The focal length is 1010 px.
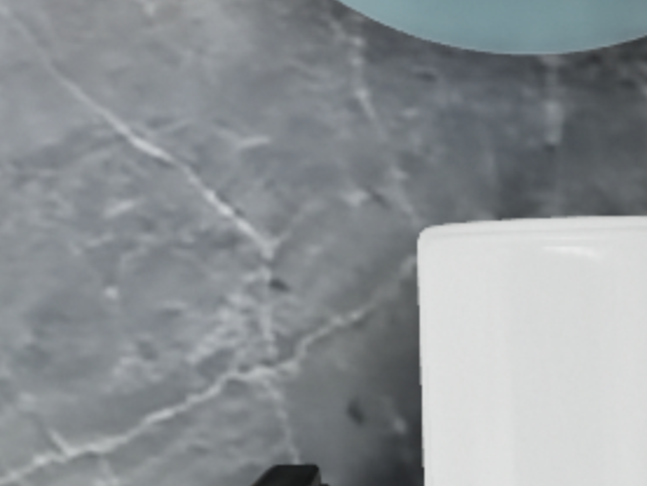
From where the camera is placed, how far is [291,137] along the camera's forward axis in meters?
0.110

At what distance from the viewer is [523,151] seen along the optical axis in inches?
4.14

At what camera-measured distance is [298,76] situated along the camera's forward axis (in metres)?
0.110

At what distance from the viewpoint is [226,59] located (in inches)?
4.41

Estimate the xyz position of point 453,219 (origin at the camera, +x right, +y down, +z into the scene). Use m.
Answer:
(0.014, -0.002, 0.107)

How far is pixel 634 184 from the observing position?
0.103 meters

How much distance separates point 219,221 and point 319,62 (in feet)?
0.065

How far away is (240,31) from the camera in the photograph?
0.367 feet

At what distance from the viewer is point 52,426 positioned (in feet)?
0.376

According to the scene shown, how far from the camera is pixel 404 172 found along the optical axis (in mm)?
108

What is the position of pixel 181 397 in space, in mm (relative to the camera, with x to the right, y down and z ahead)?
(-14, 16, 112)

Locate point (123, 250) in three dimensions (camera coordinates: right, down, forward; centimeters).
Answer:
(-2.0, 0.1, 11.4)

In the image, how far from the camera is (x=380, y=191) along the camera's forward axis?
0.355 feet
